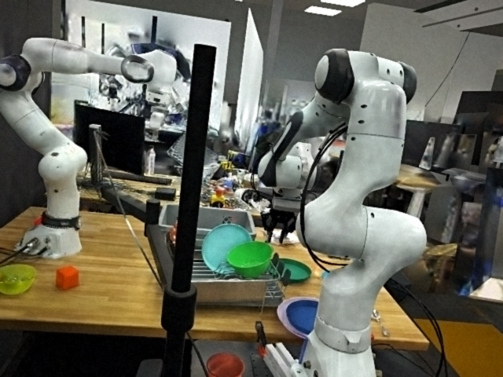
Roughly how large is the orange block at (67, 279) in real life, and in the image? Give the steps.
True size ≈ 6.9 cm
Edges: (67, 266), (67, 288)
Size in the image = 288 − 266 = 22 px
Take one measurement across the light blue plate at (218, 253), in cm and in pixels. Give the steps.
True size ≈ 17.6 cm
Edges: (202, 259), (242, 227)
Size in the image = √((242 − 202)² + (259 − 227)²) = 51 px
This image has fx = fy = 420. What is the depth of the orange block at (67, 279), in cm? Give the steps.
Depth = focal length × true size ÷ size in the image = 420 × 6.9 ÷ 22 = 131.7 cm
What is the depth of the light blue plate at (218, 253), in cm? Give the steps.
Depth = focal length × true size ÷ size in the image = 420 × 17.6 ÷ 51 = 144.9 cm
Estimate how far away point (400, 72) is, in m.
0.87
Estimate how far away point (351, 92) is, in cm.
83.8
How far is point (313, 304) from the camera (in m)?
1.40
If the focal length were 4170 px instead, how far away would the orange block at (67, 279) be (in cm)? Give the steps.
Depth = focal length × true size ÷ size in the image = 4170 × 6.9 ÷ 22 = 1307.9 cm
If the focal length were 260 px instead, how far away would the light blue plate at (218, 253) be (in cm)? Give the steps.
Depth = focal length × true size ÷ size in the image = 260 × 17.6 ÷ 51 = 89.7 cm
